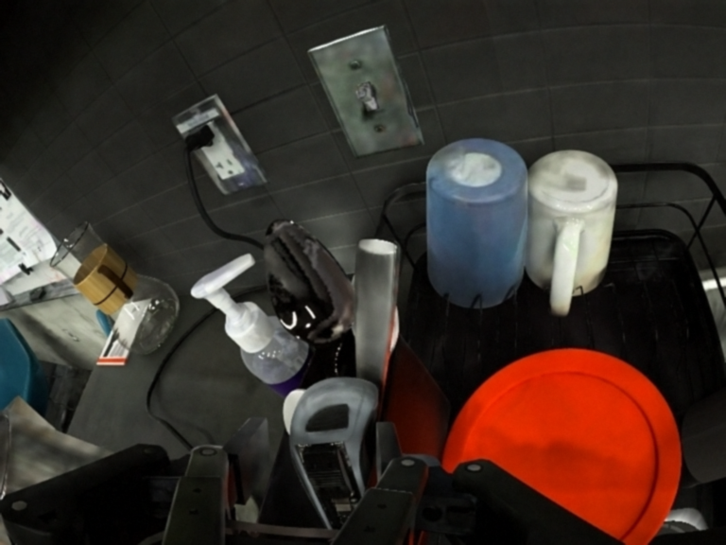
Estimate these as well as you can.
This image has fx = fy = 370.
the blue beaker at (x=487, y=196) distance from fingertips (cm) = 16.7
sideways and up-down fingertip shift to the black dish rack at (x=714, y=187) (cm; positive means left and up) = [-30.9, 14.3]
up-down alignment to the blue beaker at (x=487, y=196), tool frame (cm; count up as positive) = 12.0
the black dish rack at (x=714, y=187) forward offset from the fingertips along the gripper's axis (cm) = 5.1
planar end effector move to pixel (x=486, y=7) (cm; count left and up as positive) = [-10.6, 26.5]
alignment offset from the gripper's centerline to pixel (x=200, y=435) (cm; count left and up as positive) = [17.7, -11.7]
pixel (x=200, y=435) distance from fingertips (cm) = 32.1
